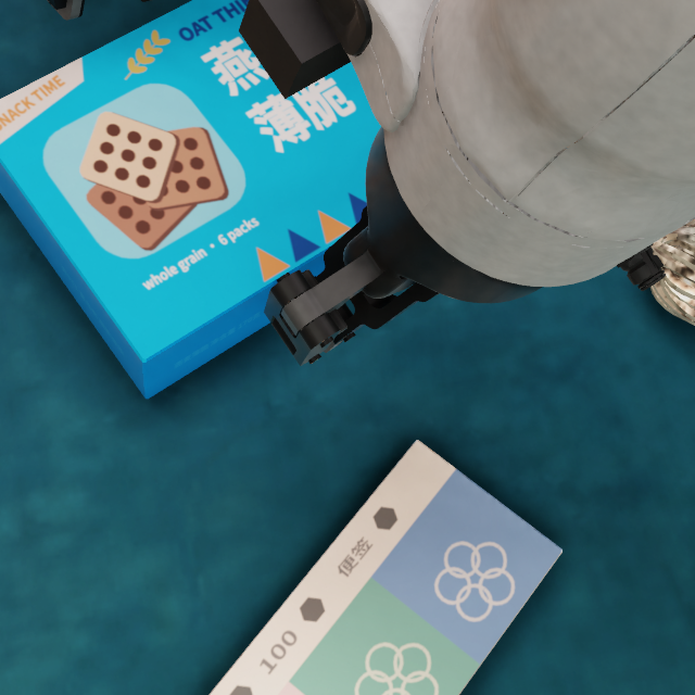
1. I'd like the distance from the camera to the flat box @ (415,557).
1: 0.114 meters
2: 0.512 meters
3: 0.242 meters
2: 0.512 meters
2. How much distance separates the camera from the point at (373,602)?
1: 0.966 meters
2: 0.502 meters
2: 0.502 meters
3. What is the distance between the camera and the point at (502,117)?
1: 0.186 meters
2: 0.282 meters
2: 0.282 meters
4. Can you tell how far the point at (207,58) is from the camera?
1: 0.333 meters
2: 0.199 meters
3: 0.558 meters
3: 0.558 meters
5. From this vantage point, how far off is the point at (591,217)?
1: 0.165 meters
2: 0.094 meters
3: 0.292 meters
4: 0.053 meters
3: 0.292 meters
